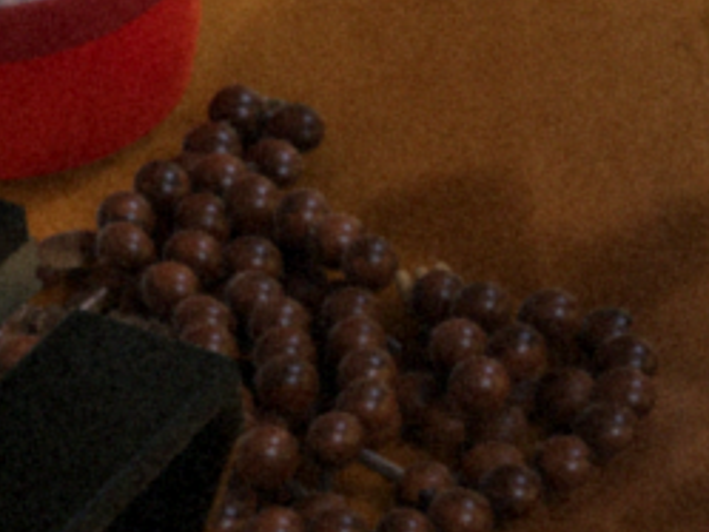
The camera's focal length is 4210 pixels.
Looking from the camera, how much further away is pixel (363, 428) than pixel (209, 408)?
Pixel (363, 428) is farther from the camera than pixel (209, 408) by 176 mm.
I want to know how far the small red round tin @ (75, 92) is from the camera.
The estimated depth of the small red round tin @ (75, 92) from the camera is 654 mm.
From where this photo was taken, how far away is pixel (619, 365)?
From where the picture was taken, pixel (619, 365) is about 604 mm away.
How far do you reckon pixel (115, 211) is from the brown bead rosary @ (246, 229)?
The vector from pixel (115, 211) to the brown bead rosary @ (246, 229) has a length of 20 mm.
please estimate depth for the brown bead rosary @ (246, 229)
The camera depth at the brown bead rosary @ (246, 229) is 635 mm.
